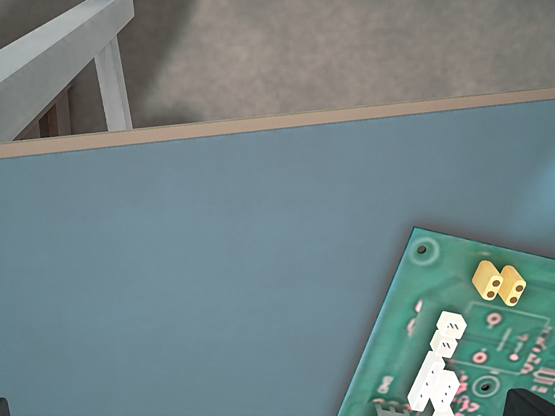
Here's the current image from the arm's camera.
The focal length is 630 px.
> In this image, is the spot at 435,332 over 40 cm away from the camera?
nope
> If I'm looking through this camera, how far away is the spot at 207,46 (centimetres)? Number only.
92.2
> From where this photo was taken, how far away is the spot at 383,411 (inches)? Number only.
10.0
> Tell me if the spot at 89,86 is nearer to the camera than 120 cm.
yep
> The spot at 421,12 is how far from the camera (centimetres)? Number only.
92.2
